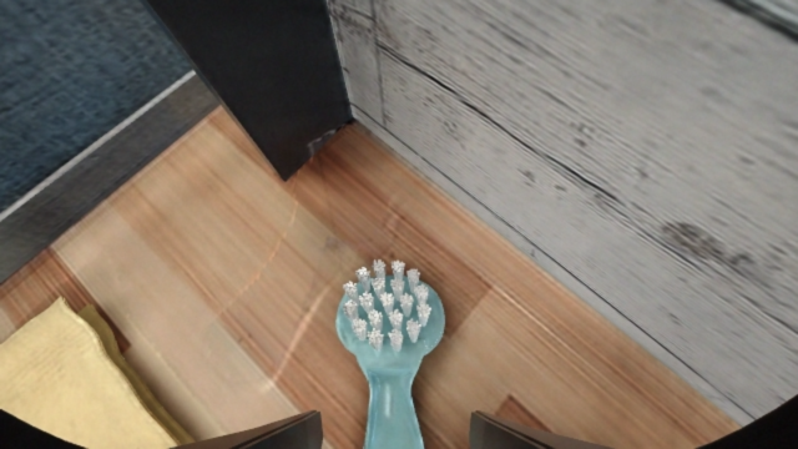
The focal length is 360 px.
how far is the spot at pixel (49, 324) in front of gripper along the direction its pointing
Options: 33 millimetres | 23 millimetres
33 millimetres
how far is the blue brush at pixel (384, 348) in front of gripper along the direction its pointing
24 millimetres
how far is the spot at pixel (152, 415) in front of gripper along the direction its pointing
17 millimetres
how far is the spot at pixel (157, 437) in front of gripper along the direction its pointing
12 millimetres
Side offset from my fingertips to the blue brush?
4 millimetres left
Shift the hand to face the spot at pixel (157, 437): how much over and up or down?
Options: 85 millimetres left, 21 millimetres down | 85 millimetres right, 21 millimetres up | 85 millimetres right, 21 millimetres down | 85 millimetres left, 21 millimetres up
85 millimetres left, 21 millimetres down
